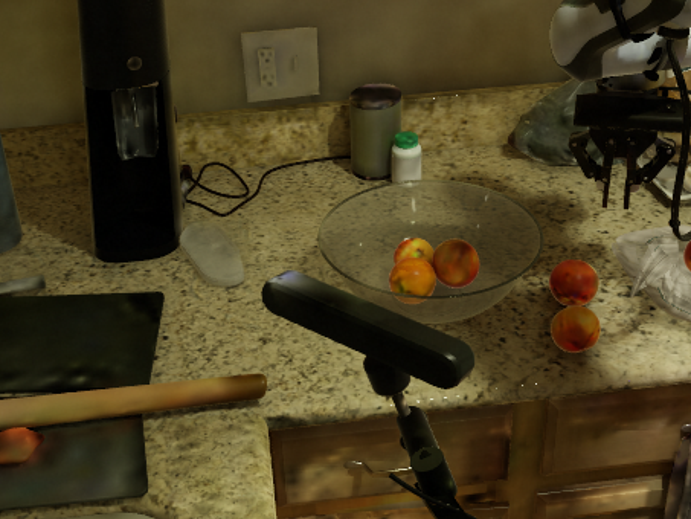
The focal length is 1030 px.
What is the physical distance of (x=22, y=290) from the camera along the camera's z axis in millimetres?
1464

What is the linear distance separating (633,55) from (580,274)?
1.161 ft

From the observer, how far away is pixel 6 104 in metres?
1.68

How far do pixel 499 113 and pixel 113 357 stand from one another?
0.82 metres

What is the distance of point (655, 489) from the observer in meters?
1.45

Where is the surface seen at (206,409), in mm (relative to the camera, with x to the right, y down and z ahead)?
(-168, 181, 1250)

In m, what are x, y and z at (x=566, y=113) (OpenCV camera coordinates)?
(0.364, -0.240, 1.701)

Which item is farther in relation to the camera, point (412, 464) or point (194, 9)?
point (194, 9)

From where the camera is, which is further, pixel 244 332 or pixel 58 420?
pixel 244 332

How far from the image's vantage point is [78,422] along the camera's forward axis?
1229 mm

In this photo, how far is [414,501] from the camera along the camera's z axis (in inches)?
55.89

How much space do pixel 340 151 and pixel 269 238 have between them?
11.03 inches

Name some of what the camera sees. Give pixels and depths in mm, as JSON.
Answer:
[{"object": "canister", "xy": [365, 101], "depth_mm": 1655}, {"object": "black soda maker", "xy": [133, 154], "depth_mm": 1480}, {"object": "black mat", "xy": [20, 361], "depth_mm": 1328}]

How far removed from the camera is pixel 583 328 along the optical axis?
1.28 meters

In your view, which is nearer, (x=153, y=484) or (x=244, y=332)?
(x=153, y=484)

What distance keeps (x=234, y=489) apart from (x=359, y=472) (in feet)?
0.84

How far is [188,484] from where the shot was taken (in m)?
1.15

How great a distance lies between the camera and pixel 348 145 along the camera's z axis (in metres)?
1.78
